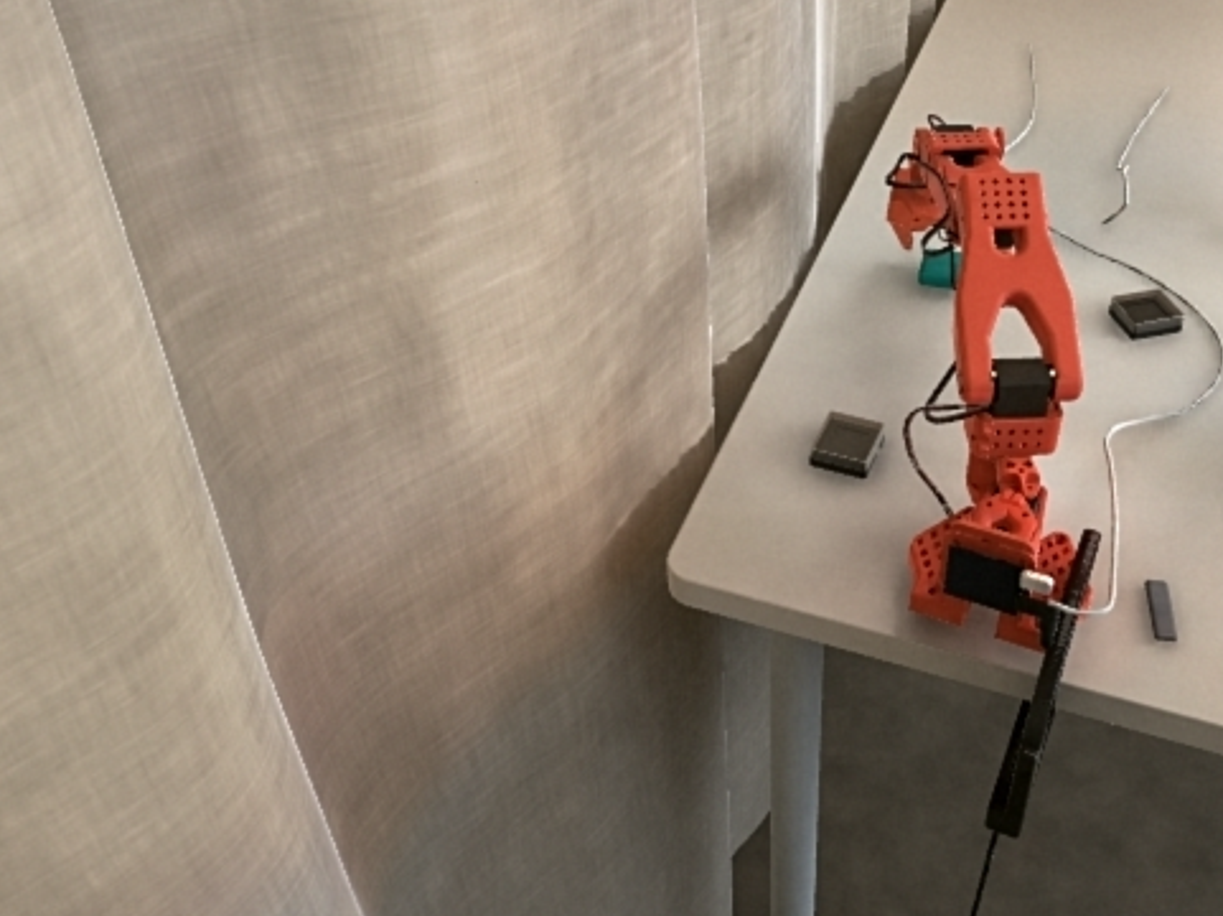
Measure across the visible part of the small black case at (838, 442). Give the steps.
Actual span ~ 4.5 cm
Edges: (816, 437), (879, 452)
Span in the image = sqrt((879 - 816)**2 + (452 - 437)**2) = 65 px
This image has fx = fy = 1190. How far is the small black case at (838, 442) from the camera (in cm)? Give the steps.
Distance = focal length * actual span / span in the image = 1190 * 4.5 / 65 = 82.4 cm
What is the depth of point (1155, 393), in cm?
90.1
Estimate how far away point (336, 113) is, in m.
0.52
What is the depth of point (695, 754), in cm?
106.0
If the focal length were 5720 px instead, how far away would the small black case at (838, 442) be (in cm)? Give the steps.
Distance = focal length * actual span / span in the image = 5720 * 4.5 / 65 = 396.0 cm
